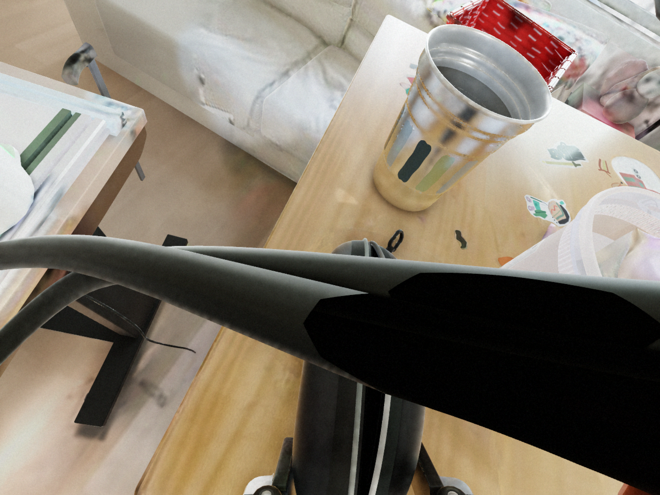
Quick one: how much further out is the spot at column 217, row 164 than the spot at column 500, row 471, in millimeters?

1164

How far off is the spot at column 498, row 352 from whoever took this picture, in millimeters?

16

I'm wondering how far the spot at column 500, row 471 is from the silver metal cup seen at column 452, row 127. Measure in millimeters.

238

